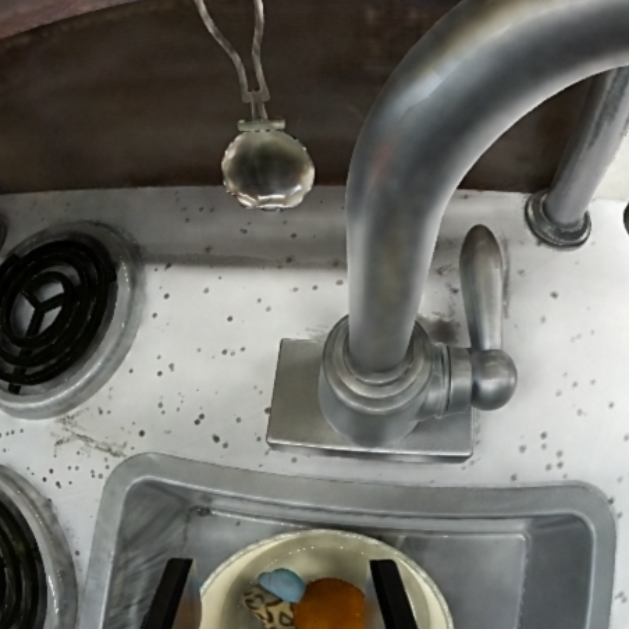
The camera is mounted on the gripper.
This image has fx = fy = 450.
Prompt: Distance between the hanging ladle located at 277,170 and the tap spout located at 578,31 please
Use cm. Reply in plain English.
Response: From the hanging ladle located at 277,170 to the tap spout located at 578,31 it is 15.3 cm.

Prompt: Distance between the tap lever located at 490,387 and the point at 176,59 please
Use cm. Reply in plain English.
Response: From the tap lever located at 490,387 to the point at 176,59 it is 21.3 cm.

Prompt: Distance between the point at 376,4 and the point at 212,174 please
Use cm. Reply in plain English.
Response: From the point at 376,4 to the point at 212,174 it is 15.8 cm.

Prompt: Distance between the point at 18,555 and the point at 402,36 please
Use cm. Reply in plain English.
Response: From the point at 18,555 to the point at 402,36 it is 32.0 cm.

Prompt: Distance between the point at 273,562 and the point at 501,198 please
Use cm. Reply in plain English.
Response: From the point at 273,562 to the point at 501,198 it is 25.5 cm.

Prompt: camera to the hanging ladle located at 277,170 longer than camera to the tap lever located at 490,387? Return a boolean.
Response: true

